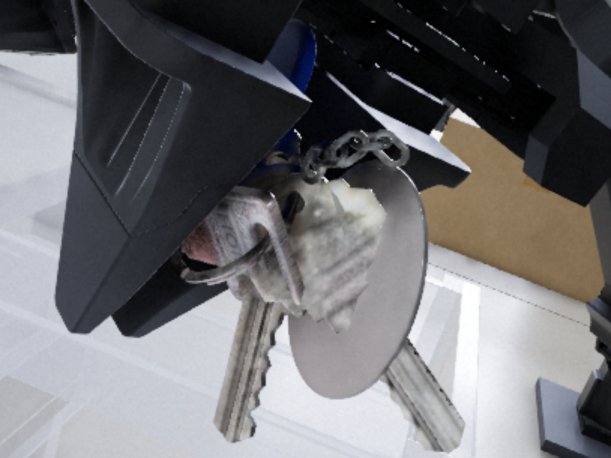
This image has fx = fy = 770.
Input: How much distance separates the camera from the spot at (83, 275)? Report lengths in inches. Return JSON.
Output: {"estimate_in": 5.8}
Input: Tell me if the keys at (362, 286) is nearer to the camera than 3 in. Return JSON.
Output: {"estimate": false}
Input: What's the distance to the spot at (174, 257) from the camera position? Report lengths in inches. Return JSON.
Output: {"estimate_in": 5.6}
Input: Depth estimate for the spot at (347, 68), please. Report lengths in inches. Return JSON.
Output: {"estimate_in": 5.9}
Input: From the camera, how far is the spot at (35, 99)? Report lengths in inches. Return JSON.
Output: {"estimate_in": 15.6}
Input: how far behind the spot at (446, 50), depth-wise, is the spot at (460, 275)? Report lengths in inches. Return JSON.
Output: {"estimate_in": 39.0}
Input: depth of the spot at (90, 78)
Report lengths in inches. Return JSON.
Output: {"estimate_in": 5.5}
